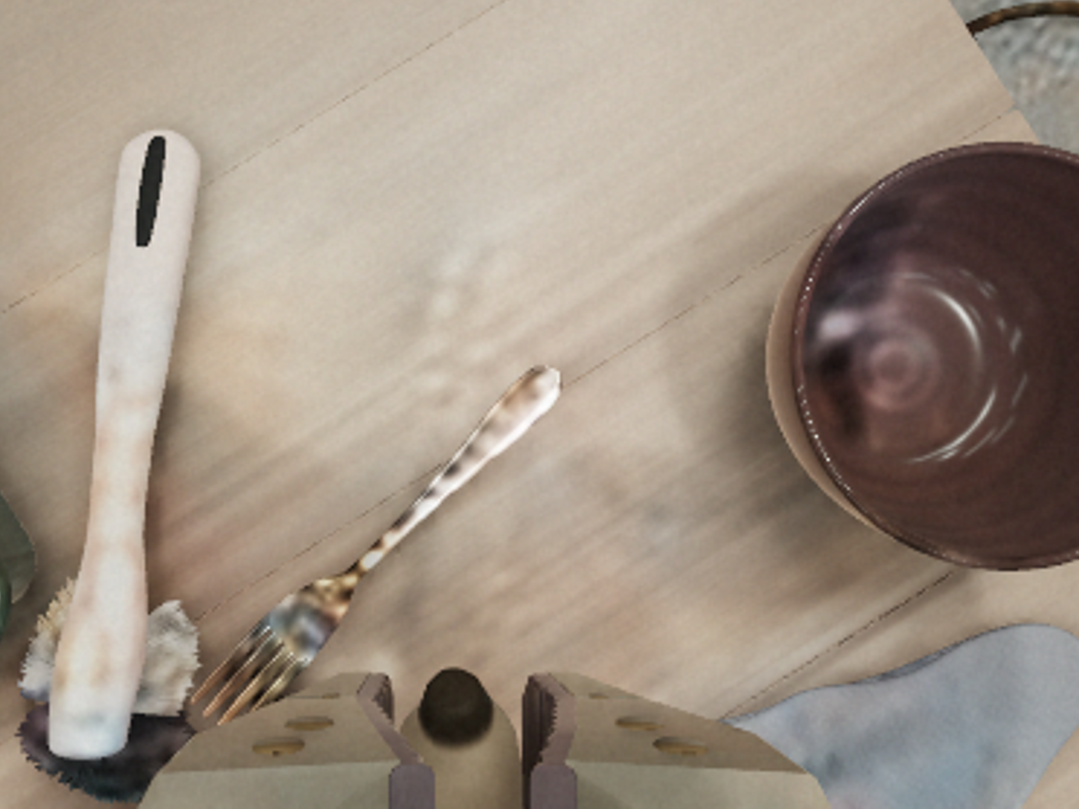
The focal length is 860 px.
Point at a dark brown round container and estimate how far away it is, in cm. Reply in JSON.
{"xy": [891, 343], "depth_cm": 34.9}
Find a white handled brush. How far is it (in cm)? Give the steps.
Location: (137, 726)
Endpoints: (102, 799), (139, 136)
Span in the image = sqrt((139 - 102)^2 + (799 - 136)^2) = 664 px
Real span ≈ 25.9 cm
Distance = focal length * real span / span in the image = 860 * 25.9 / 664 = 33.5 cm
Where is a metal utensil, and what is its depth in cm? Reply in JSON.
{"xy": [294, 616], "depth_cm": 35.3}
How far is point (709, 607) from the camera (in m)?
0.355
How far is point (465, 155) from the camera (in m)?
0.359
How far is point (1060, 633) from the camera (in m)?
0.346
